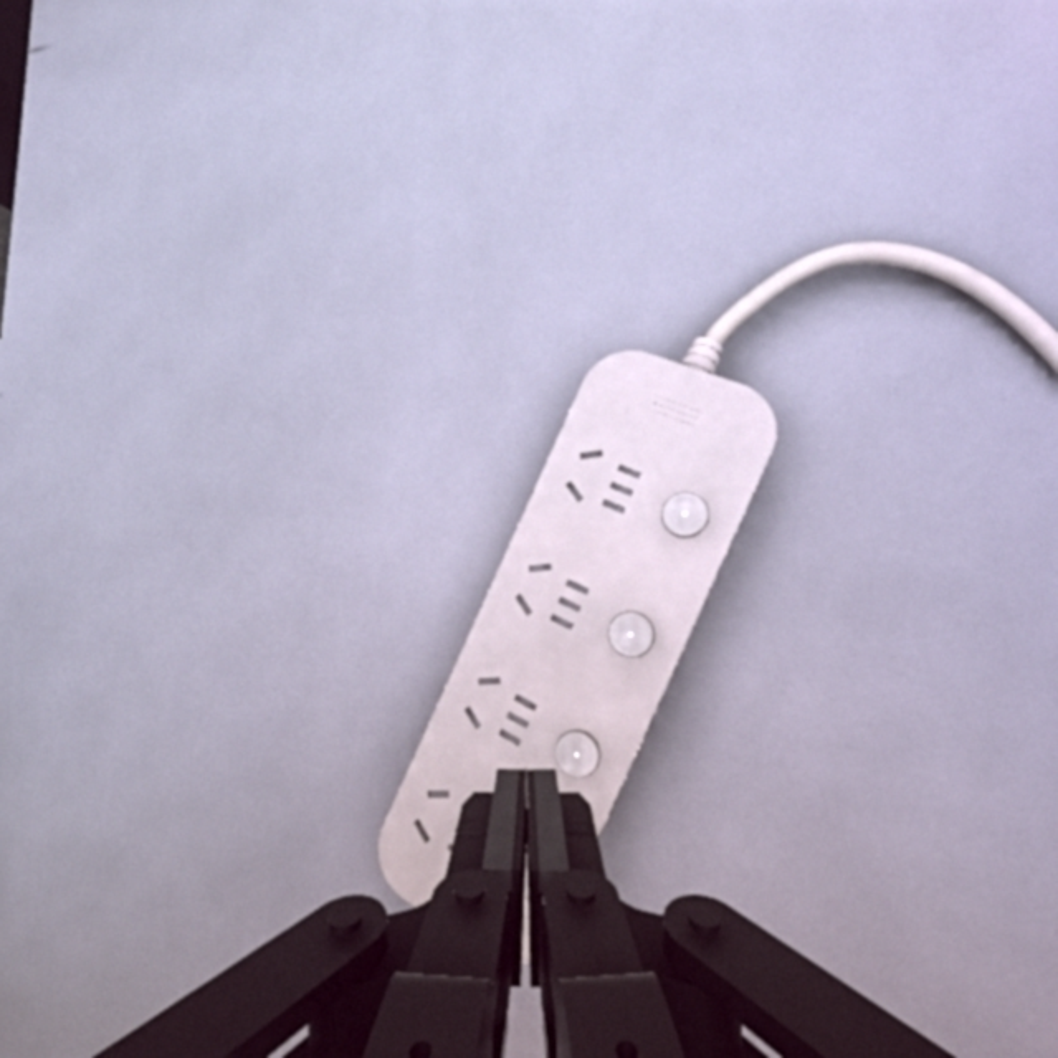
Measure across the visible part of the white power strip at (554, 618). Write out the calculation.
Actual size: about 6.6 cm
Opposite edges: (489, 589), (672, 672)
Size in the image = sqrt((672 - 489)^2 + (672 - 589)^2) = 201 px
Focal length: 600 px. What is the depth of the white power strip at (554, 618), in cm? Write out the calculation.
Depth = focal length * actual size / size in the image = 600 * 6.6 / 201 = 19.7 cm
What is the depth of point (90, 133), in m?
0.320
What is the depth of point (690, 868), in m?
0.212
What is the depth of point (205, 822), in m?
0.260
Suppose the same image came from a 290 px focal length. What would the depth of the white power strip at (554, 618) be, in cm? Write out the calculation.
Depth = focal length * actual size / size in the image = 290 * 6.6 / 201 = 9.5 cm
